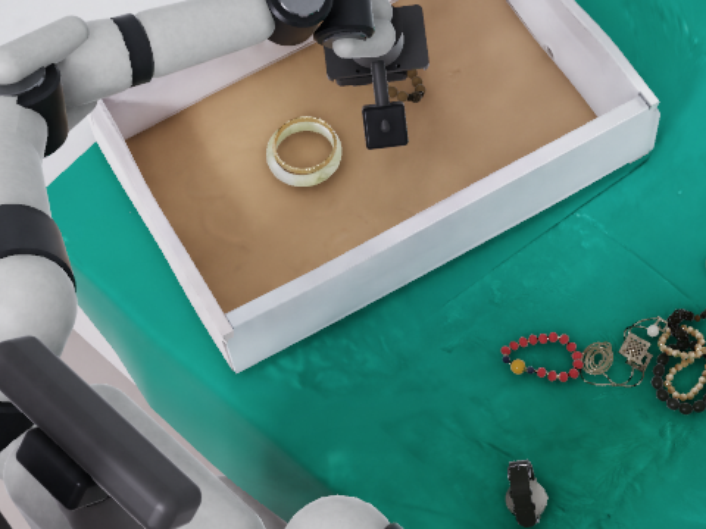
Q1. Which of the point at (x=106, y=2) or the black strap wristwatch @ (x=536, y=498) is the shorter distance from the camera?
A1. the black strap wristwatch @ (x=536, y=498)

Q2. What depth does the camera see the point at (x=374, y=47) at?
A2. roughly 1.69 metres

Q3. how far away is the point at (x=106, y=479) from the camera in this shot
A3. roughly 1.15 metres

Q4. What's the depth of the black bead bracelet @ (x=655, y=381) in this frame?
A4. roughly 1.75 metres

Q5. Distance between the jade bangle @ (x=293, y=178) and the point at (x=171, y=509) please
A5. roughly 0.78 metres

Q6. Depth to the jade bangle @ (x=293, y=178), please.
A6. roughly 1.87 metres

Q7. Compare the depth of the point at (x=606, y=278) and the point at (x=163, y=16); which is closer to the camera?
A7. the point at (x=163, y=16)

Q8. How far is the gold bead necklace @ (x=684, y=362) from me, looking through this camera?
A8. roughly 1.76 metres

